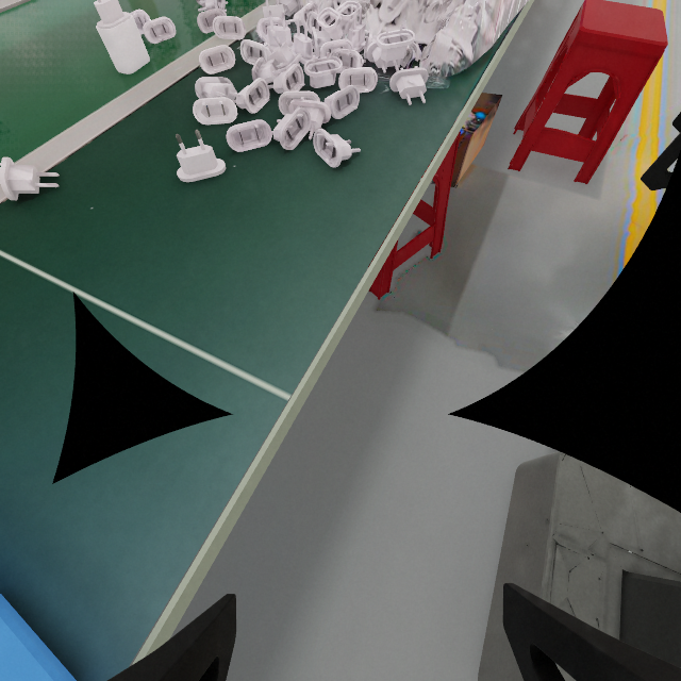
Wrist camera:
Would you say the spot at (15, 673) is left or right of the gripper? -> Left
Would you say the spot at (310, 108) is left or right of the gripper? -> Left
Would you say the spot at (30, 192) is left or right of the gripper? -> Left
Looking down the gripper's axis, how far ahead of the tips is the spot at (310, 108)? -> 272 mm
